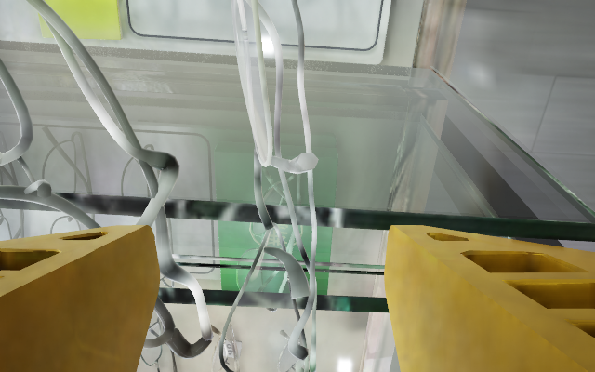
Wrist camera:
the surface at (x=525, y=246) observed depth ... 0.063 m
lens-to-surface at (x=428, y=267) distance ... 0.060 m
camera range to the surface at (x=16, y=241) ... 0.066 m
